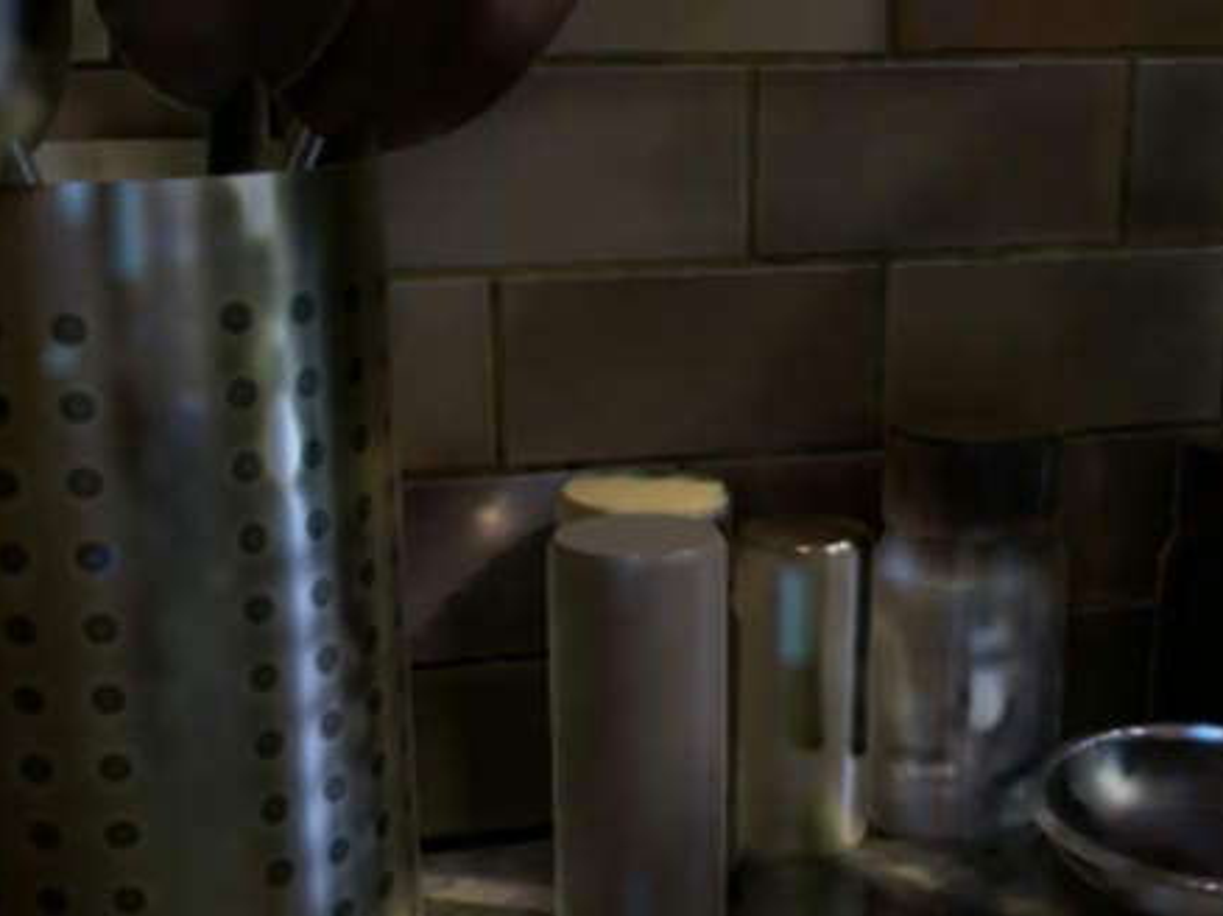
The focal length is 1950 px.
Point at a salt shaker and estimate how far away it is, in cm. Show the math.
Position in the image: (671, 643)
Edge pixels: (553, 756), (725, 756)
Size in the image = 725 - 553 = 172 px
Actual size ≈ 3.7 cm
Depth = focal length · actual size / size in the image = 1950 · 3.7 / 172 = 41.9 cm
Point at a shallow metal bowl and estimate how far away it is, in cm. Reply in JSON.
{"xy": [1146, 797], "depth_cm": 50.4}
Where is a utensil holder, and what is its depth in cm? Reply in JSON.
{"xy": [219, 668], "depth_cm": 36.3}
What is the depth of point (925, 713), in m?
0.49
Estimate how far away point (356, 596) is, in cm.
38.4
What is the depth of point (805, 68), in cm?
47.7
